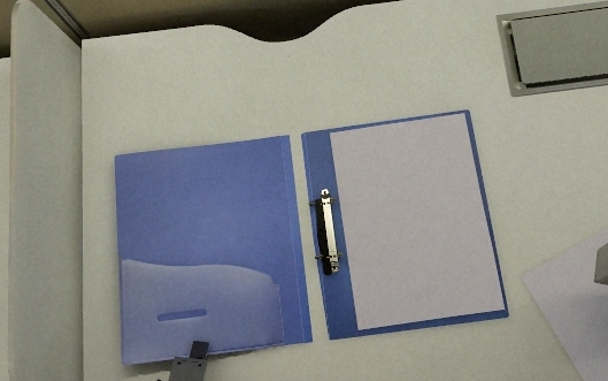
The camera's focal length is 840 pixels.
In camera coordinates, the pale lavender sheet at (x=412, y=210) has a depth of 1.27 meters.
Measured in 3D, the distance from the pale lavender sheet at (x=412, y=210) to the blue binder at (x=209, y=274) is 0.31 meters.
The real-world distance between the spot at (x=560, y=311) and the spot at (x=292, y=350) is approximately 0.38 meters.
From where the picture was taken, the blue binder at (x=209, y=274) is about 1.27 meters away.
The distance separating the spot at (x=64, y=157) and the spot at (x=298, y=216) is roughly 0.37 meters.
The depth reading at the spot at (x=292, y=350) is 1.25 meters.
